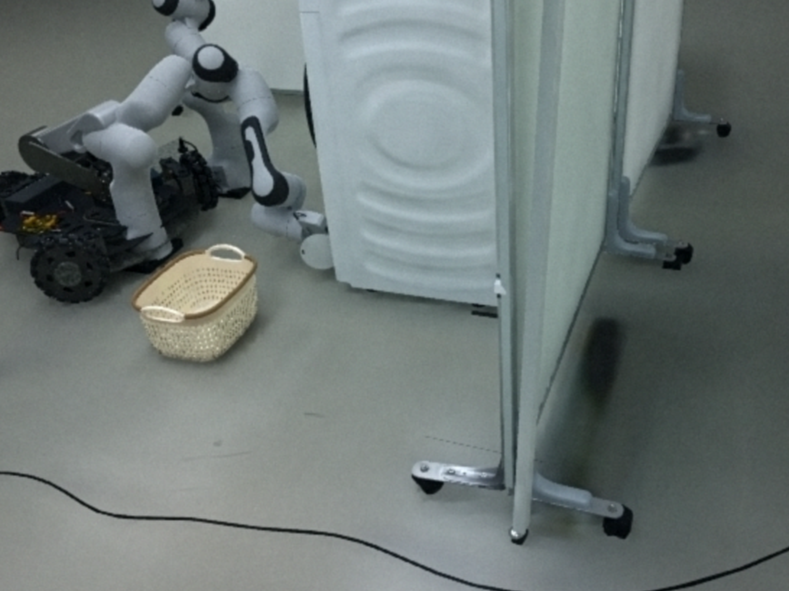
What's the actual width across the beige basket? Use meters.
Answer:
0.32
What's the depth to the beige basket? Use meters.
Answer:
1.88
